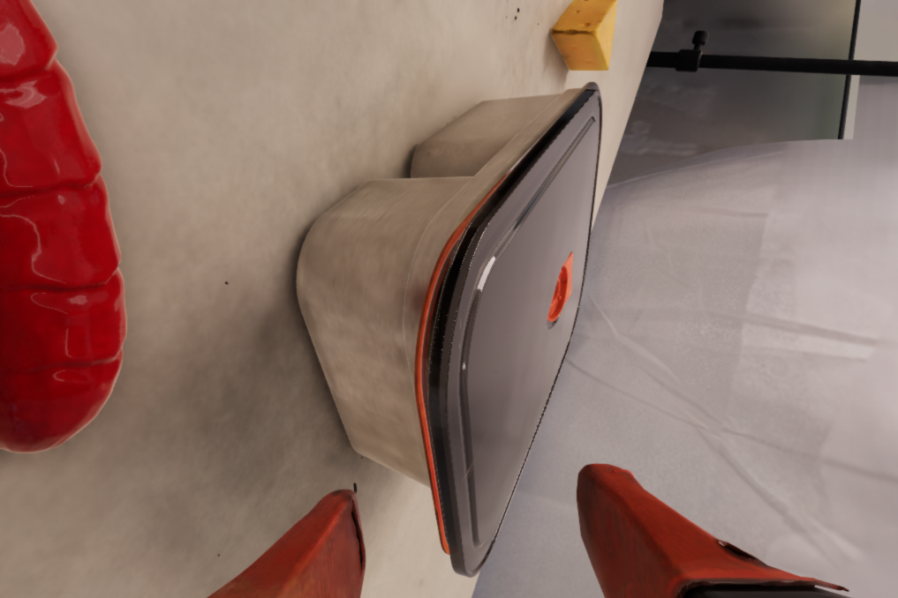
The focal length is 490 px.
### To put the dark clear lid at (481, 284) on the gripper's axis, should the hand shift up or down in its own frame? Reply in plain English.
In the tool frame, the vertical direction toward the dark clear lid at (481, 284) is up.

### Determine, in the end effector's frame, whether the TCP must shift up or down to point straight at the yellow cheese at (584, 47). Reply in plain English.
To aim directly at the yellow cheese at (584, 47), the end effector must shift, in its own frame, up.

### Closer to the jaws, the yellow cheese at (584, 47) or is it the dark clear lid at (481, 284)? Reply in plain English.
For the yellow cheese at (584, 47) versus the dark clear lid at (481, 284), the item nearer the tool tip is the dark clear lid.

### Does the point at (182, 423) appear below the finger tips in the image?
No.

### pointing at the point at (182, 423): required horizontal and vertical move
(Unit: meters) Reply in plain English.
In the plane perpendicular to the gripper's axis, the tool must move to align with the point at (182, 423) by 0.085m left and 0.008m up.

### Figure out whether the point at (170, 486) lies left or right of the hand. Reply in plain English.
The point at (170, 486) is positioned to the gripper's left.

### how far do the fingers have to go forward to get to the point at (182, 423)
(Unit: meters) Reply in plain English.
The fingertips would come level with the point at (182, 423) after a forward move of 0.036m.

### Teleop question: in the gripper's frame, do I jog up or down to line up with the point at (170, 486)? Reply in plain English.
In the end effector's frame, pointing straight at the point at (170, 486) requires the gripper to move down.

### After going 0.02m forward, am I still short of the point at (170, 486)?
Yes

